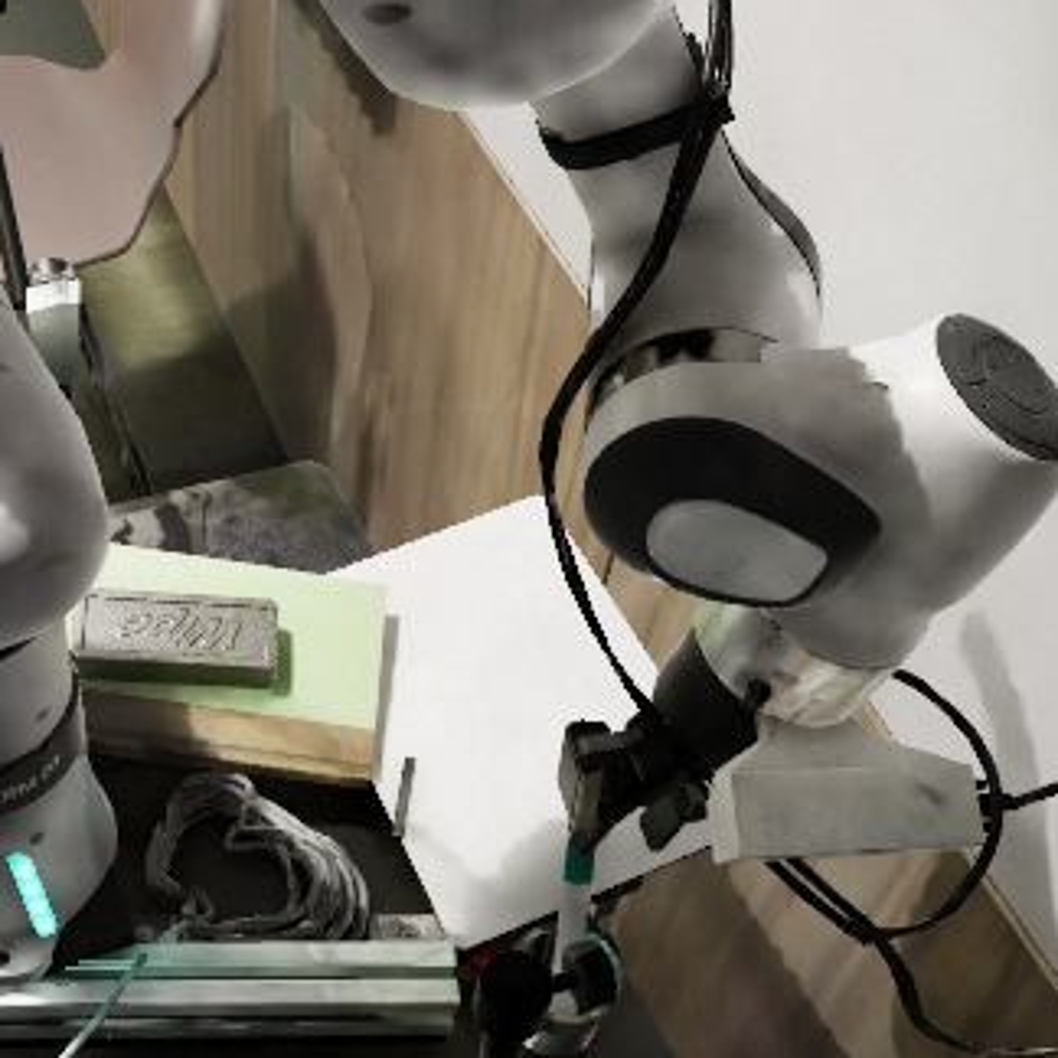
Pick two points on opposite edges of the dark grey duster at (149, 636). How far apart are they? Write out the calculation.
Real size ≈ 12.4 cm
Opposite edges: (72, 632), (277, 643)
Size in pixels = √((277 - 72)² + (643 - 632)²) = 205 px
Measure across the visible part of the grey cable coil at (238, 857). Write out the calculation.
Real size ≈ 12.4 cm
Opposite edges: (147, 857), (349, 857)
Size in pixels = 349 - 147 = 202 px
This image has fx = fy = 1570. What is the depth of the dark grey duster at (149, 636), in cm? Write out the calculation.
Distance = focal length × real size / size in pixels = 1570 × 12.4 / 205 = 95.0 cm
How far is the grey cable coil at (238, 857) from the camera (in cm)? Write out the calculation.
Distance = focal length × real size / size in pixels = 1570 × 12.4 / 202 = 96.4 cm
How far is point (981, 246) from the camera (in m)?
0.90
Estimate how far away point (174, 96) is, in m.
1.56
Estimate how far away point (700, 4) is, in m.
1.12
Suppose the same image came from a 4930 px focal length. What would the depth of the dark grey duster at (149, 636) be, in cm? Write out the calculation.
Distance = focal length × real size / size in pixels = 4930 × 12.4 / 205 = 298.2 cm
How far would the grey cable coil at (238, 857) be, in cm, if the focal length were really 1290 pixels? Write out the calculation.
Distance = focal length × real size / size in pixels = 1290 × 12.4 / 202 = 79.2 cm
